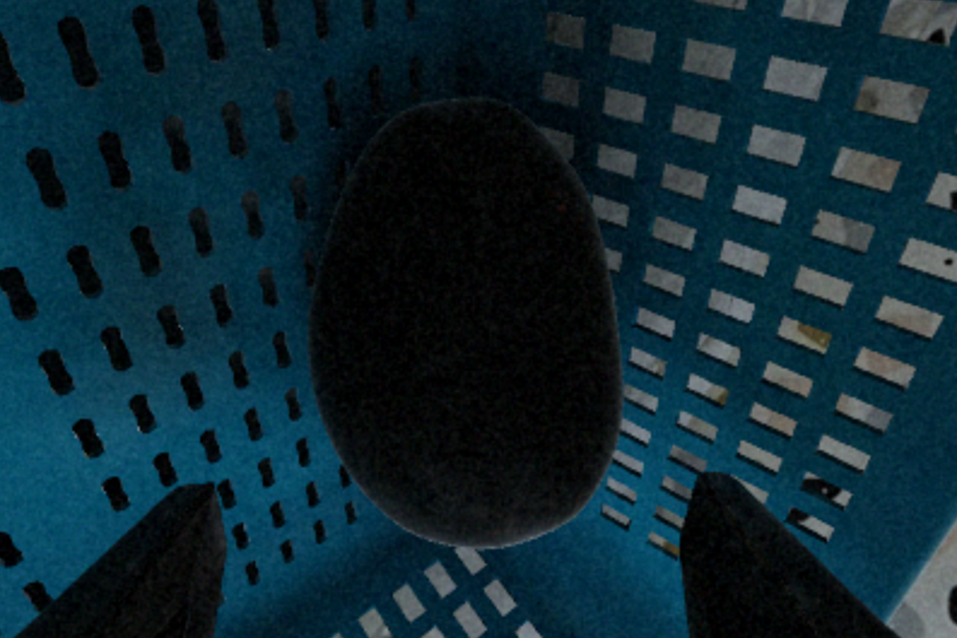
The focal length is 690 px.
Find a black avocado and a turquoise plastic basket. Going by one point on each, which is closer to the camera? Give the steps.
Black avocado: at (442, 384), depth ~ 11.2 cm
Turquoise plastic basket: at (620, 631), depth ~ 18.3 cm
Depths: 11.2 < 18.3
Closer: black avocado
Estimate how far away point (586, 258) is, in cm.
11.5
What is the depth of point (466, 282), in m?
0.11
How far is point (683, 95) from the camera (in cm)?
11.3
